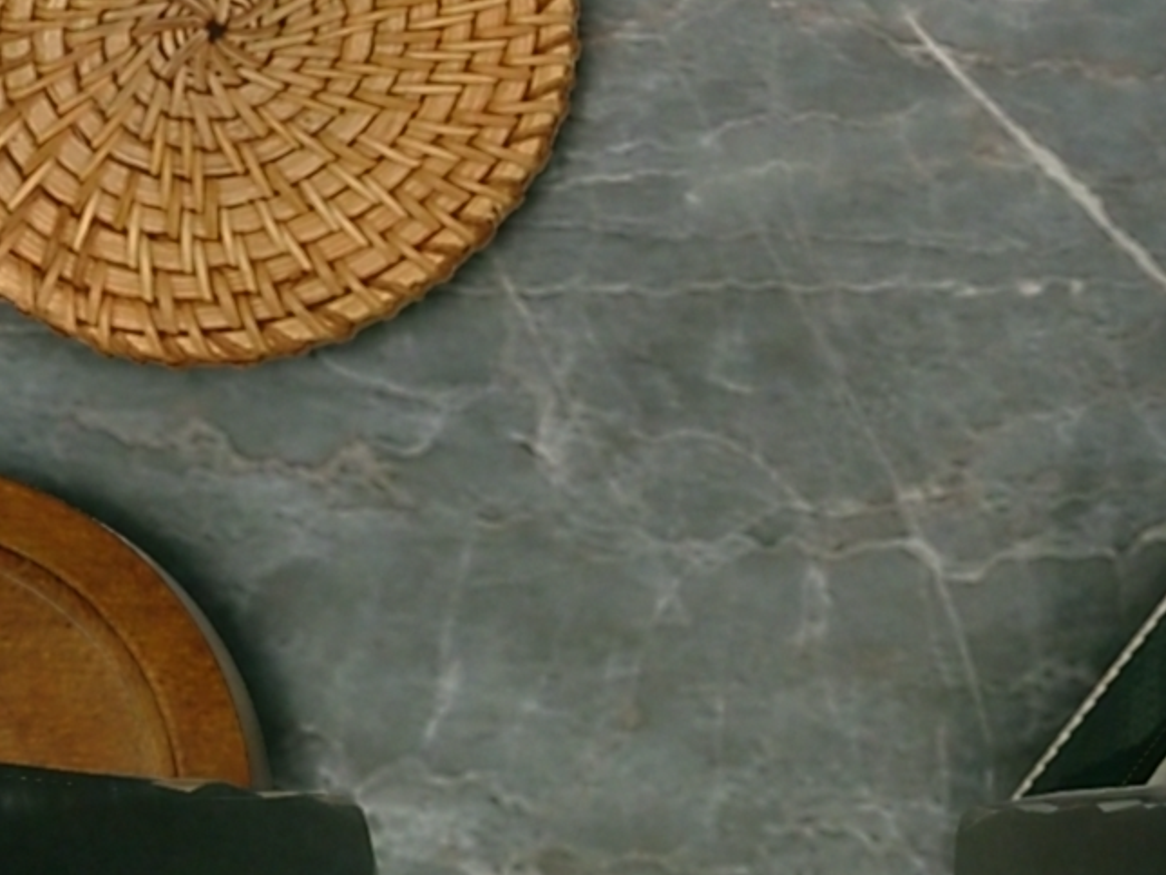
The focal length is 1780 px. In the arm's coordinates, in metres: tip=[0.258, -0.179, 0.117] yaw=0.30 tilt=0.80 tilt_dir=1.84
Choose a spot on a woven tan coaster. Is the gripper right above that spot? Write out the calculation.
Woven tan coaster: at (261, 178)
Going straight down, the gripper lands at: (684, 868)
Error right in the image ≈ -0.064 m
Error up in the image ≈ 0.101 m
Image right, in the arm's axes = (cos(yaw), sin(yaw)) = (cos(0.30), sin(0.30)) = (0.955, 0.296)
Image up, in the arm's axes = (-sin(yaw), cos(yaw)) = (-0.296, 0.955)
Move = error right × image right + error up × image up = -0.064 × (0.955, 0.296) + 0.101 × (-0.296, 0.955) = (-0.091, 0.078) m
Target = tip + move = (0.258, -0.179) + (-0.091, 0.078) = (0.167, -0.101) m
Distance to move = √((-0.091)² + 0.078²) = 0.120 m
Lined up (within 0.02 m)? 0.120 ≥ 0.02, so no
